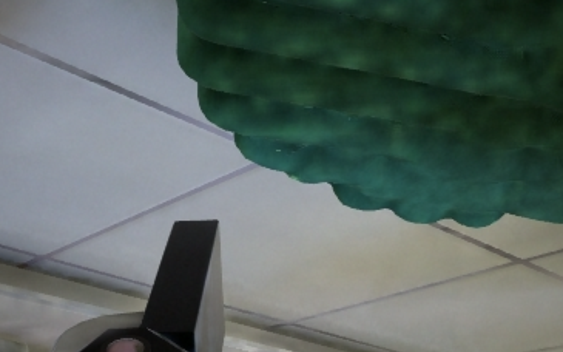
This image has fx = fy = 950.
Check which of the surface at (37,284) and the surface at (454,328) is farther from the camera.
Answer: surface at (454,328)
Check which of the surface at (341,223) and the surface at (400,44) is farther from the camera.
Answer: surface at (341,223)
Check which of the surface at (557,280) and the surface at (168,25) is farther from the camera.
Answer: surface at (557,280)
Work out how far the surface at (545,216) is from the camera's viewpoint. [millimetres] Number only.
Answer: 162
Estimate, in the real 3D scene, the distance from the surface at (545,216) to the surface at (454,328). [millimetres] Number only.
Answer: 239
